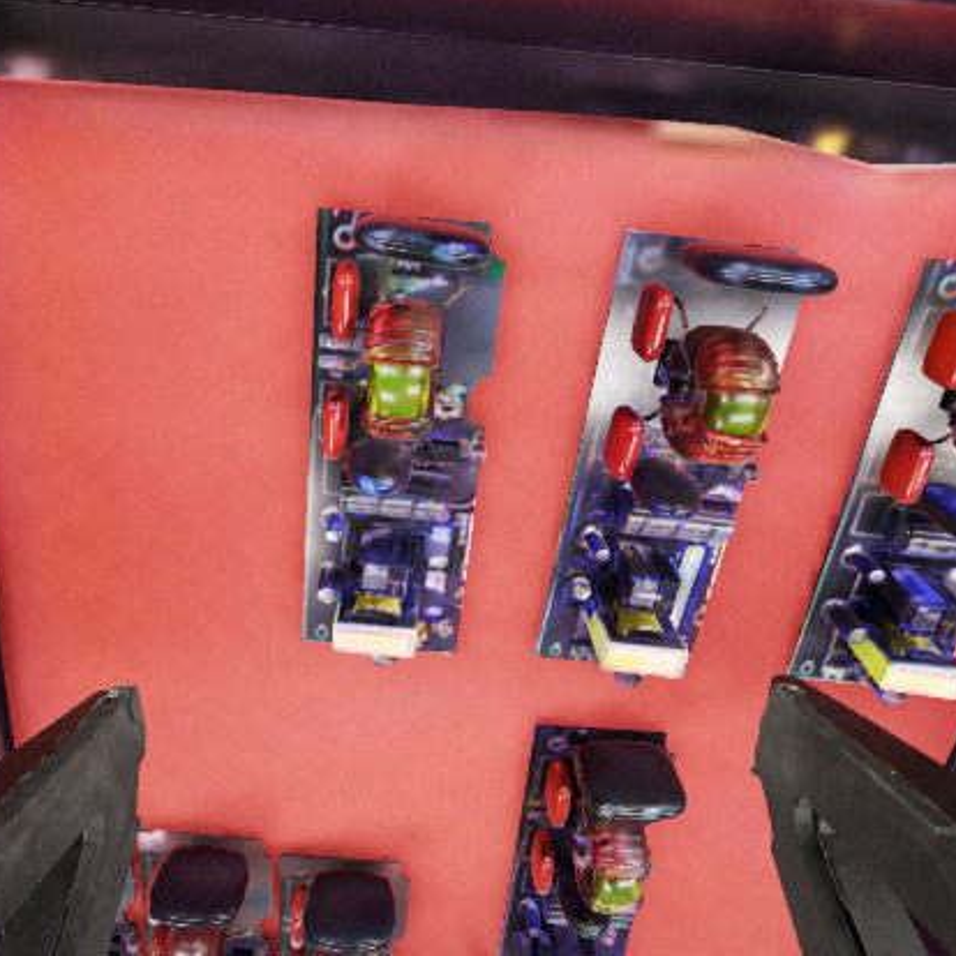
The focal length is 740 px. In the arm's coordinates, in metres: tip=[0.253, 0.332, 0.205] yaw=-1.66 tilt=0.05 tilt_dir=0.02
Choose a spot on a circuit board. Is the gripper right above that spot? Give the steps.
Circuit board: at (943, 476)
Going straight down, the gripper lands at: (434, 355)
Gap right in the image ≈ 0.182 m
Gap up in the image ≈ -0.055 m
Image right, in the arm's axes = (cos(yaw), sin(yaw)) = (cos(-1.66), sin(-1.66)) = (-0.089, -0.996)
Image up, in the arm's axes = (-sin(yaw), cos(yaw)) = (0.996, -0.089)
Move = gap right * image right + gap up * image up = 0.182 * (-0.089, -0.996) + (-0.055) * (0.996, -0.089) = (-0.071, -0.176) m
Target = tip + move = (0.253, 0.332) + (-0.071, -0.176) = (0.182, 0.156) m
Distance to move = sqrt((-0.071)^2 + (-0.176)^2) = 0.190 m
Lined up (within 0.02 m)? 0.190 >= 0.02, so no
